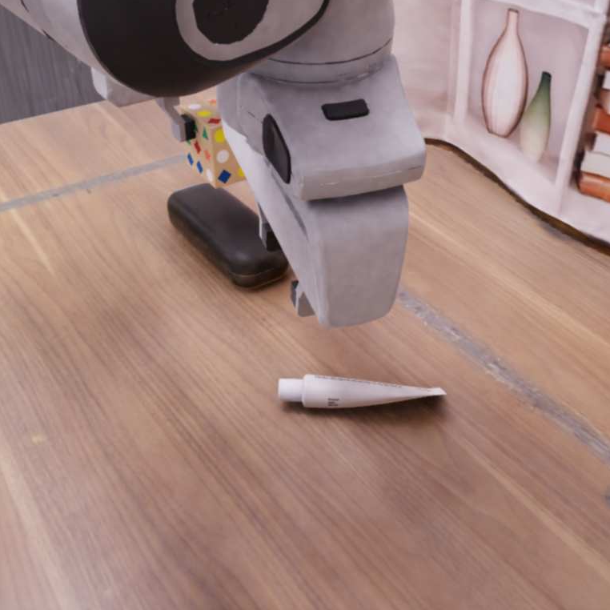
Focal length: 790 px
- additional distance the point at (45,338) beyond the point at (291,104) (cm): 30.8
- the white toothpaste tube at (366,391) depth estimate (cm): 57.7
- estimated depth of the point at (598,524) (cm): 50.8
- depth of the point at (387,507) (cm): 52.0
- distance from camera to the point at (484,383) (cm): 61.5
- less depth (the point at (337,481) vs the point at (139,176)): point at (337,481)
